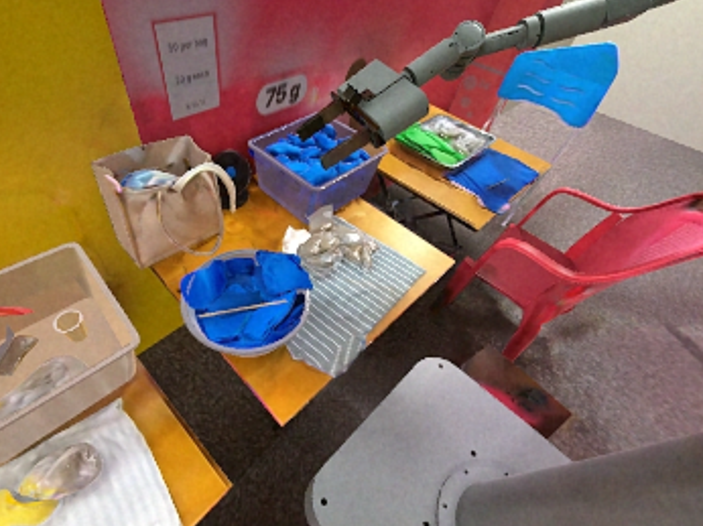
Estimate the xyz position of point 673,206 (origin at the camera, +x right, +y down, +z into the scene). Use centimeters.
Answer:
(93.0, -16.8, 121.2)

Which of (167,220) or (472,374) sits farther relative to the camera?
(472,374)

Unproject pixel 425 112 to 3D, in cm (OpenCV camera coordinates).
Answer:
(10.6, -24.2, 57.6)

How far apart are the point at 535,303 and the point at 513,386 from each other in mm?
276

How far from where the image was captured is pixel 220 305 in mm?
600

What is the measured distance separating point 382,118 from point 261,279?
0.376 m

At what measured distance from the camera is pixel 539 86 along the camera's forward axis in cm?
163.6

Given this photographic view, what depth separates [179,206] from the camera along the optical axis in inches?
24.69

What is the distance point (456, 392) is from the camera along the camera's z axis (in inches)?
34.38

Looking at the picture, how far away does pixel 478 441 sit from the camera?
808 millimetres

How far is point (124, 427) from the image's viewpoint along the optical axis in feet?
1.712

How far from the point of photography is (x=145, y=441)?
0.518m

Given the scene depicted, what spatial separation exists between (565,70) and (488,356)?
1209mm

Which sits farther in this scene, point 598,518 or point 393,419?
point 393,419

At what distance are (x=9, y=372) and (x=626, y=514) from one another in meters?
0.941

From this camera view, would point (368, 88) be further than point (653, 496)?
Yes

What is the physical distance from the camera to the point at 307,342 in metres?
0.667

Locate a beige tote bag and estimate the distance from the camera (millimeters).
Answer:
[171,210], 622 millimeters

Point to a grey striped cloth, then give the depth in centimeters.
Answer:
[324,338], 68.3 centimeters
